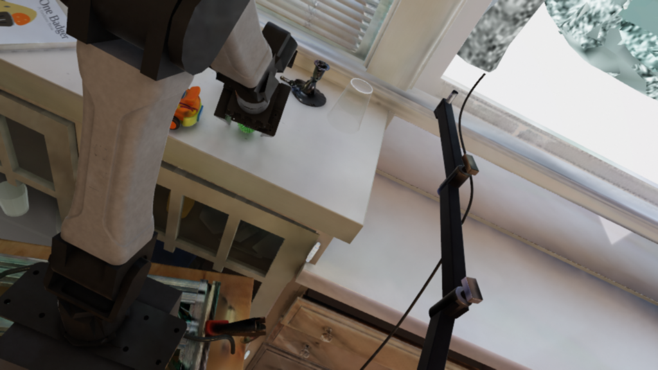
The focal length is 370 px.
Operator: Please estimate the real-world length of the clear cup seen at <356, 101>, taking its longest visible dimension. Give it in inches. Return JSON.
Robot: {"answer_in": 5.0}
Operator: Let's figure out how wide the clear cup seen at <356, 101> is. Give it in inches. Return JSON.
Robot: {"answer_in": 2.7}
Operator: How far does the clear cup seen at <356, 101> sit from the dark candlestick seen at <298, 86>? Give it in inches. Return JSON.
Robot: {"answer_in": 6.6}
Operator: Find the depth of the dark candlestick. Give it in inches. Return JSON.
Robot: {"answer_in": 35.9}
